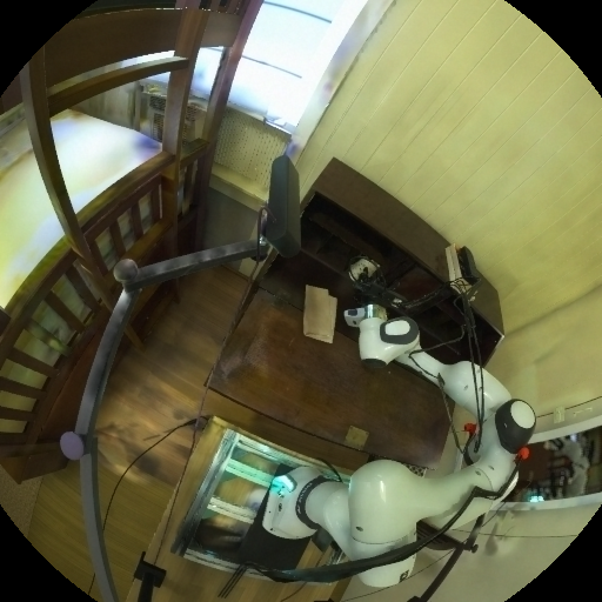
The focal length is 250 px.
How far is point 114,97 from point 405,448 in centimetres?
215.9

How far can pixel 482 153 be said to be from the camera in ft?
1.974

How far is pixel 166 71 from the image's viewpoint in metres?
0.314

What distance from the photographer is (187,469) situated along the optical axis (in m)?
0.508

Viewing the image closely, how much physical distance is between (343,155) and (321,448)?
5.137ft

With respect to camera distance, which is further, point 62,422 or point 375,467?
point 62,422

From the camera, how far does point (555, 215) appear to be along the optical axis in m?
0.592

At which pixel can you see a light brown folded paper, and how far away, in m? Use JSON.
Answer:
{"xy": [316, 326], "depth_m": 0.770}

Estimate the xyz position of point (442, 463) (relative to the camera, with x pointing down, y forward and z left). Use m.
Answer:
(0.993, 1.128, -0.864)

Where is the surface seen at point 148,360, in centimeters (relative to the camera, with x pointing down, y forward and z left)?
(33.6, 120.8, 86.1)

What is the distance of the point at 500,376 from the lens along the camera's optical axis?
1109 millimetres

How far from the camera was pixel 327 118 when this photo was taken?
0.731 metres

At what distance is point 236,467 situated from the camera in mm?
544

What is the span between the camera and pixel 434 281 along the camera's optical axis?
80.3cm

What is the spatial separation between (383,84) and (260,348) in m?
0.935

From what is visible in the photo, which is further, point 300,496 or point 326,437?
point 326,437

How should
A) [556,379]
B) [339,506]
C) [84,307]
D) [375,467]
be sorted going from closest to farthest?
1. [375,467]
2. [339,506]
3. [84,307]
4. [556,379]

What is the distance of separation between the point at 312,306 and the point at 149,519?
1.428m
